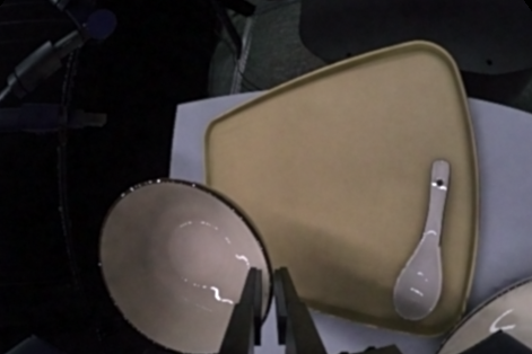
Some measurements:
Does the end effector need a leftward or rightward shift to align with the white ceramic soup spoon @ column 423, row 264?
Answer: right
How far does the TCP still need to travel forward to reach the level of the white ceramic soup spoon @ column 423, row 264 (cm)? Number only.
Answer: 2.3
